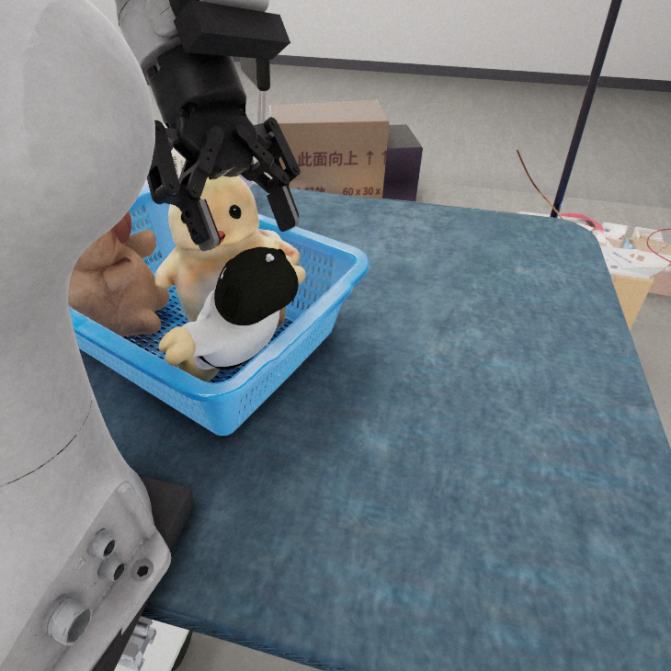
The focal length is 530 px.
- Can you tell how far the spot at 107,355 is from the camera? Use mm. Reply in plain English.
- It's roughly 549 millimetres from the lens.
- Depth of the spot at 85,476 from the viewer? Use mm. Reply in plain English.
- Its depth is about 344 millimetres.
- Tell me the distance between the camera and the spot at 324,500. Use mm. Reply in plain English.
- About 481 millimetres.
